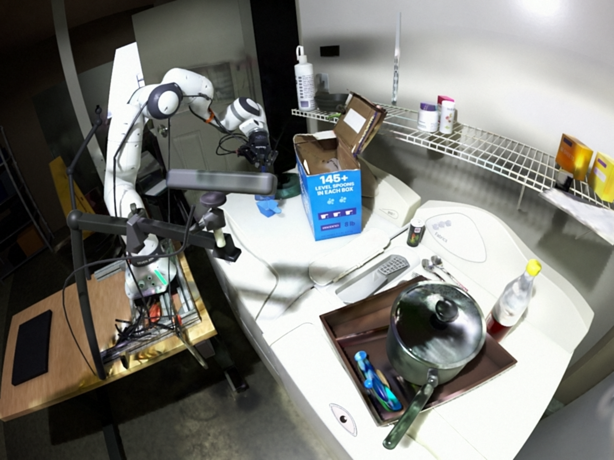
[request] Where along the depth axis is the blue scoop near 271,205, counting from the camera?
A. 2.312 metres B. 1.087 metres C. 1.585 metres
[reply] B
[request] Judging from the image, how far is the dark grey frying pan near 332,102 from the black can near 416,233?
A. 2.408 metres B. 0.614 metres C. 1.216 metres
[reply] B
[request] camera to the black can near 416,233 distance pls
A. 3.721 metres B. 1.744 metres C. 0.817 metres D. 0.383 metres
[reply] C
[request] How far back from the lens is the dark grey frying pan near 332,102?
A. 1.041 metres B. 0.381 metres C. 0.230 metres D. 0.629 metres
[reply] A
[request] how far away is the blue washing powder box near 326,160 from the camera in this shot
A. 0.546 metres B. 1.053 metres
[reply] B
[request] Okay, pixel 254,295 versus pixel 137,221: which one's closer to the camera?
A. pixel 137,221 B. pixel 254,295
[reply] A
